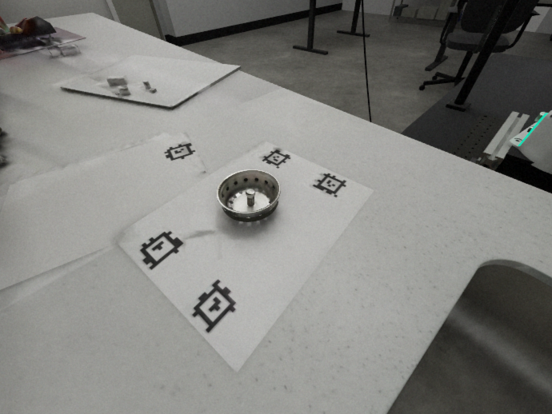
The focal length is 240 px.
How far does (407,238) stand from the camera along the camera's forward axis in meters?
0.286

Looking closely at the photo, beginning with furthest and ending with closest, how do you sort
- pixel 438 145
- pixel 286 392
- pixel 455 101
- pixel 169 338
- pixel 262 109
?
1. pixel 455 101
2. pixel 438 145
3. pixel 262 109
4. pixel 169 338
5. pixel 286 392

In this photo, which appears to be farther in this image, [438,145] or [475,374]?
[438,145]

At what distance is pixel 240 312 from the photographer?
0.232 metres

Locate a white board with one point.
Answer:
[164,78]

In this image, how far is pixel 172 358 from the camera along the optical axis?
0.684 feet

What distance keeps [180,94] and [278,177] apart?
1.288ft

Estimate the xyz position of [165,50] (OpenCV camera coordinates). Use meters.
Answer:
(-0.417, -0.590, 0.891)

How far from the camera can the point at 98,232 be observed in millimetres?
304

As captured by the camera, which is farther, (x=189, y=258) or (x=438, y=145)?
(x=438, y=145)

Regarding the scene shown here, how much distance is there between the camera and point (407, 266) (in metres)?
0.262

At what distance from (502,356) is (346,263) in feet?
0.895

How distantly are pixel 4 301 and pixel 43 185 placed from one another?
7.76 inches

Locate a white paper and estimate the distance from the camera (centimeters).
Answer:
(196,256), 27.5 centimeters

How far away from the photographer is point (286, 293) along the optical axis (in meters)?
0.243

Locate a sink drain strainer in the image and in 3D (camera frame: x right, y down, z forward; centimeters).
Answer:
(244, 205), at (-4.3, -0.3, 32.4)

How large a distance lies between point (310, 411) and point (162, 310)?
0.157 m

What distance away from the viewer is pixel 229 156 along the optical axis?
1.352 ft

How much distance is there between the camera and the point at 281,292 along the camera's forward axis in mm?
244

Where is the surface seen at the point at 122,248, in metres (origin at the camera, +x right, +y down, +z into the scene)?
(-0.186, 0.050, 0.288)
